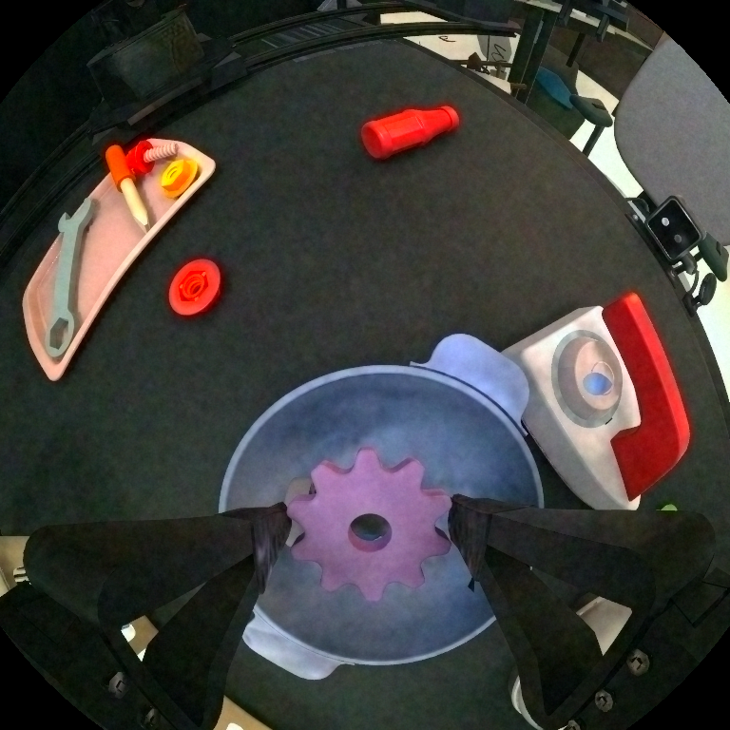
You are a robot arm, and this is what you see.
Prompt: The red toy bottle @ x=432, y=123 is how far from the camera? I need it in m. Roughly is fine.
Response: 0.17 metres

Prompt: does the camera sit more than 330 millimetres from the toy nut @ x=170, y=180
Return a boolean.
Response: false

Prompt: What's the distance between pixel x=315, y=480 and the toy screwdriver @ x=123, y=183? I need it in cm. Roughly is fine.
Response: 28 centimetres

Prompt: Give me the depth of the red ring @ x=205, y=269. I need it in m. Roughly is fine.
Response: 0.16 metres

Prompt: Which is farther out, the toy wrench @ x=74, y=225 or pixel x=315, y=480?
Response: the toy wrench @ x=74, y=225

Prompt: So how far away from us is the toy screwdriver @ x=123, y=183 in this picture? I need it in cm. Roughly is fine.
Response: 17 centimetres

